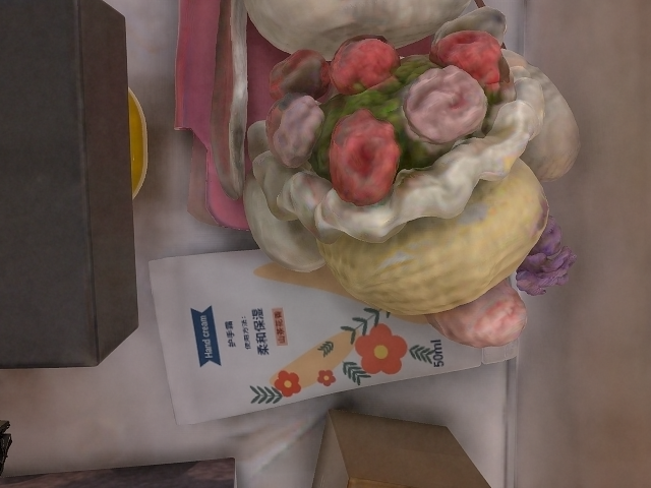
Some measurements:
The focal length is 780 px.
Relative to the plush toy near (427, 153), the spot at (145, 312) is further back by 9.2 cm.
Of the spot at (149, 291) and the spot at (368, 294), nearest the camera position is the spot at (368, 294).
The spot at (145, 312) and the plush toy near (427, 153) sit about 12.8 cm from each other.
